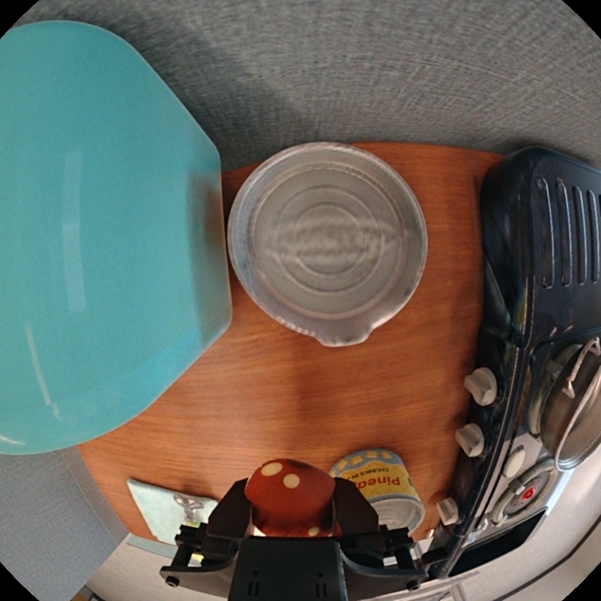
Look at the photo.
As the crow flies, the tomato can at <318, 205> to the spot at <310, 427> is 15.9 centimetres.
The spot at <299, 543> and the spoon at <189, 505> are 21.3 centimetres apart.
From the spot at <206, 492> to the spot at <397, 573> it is 20.6 centimetres.
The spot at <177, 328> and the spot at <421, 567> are 34.7 centimetres apart.
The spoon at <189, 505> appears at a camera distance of 19.4 centimetres.
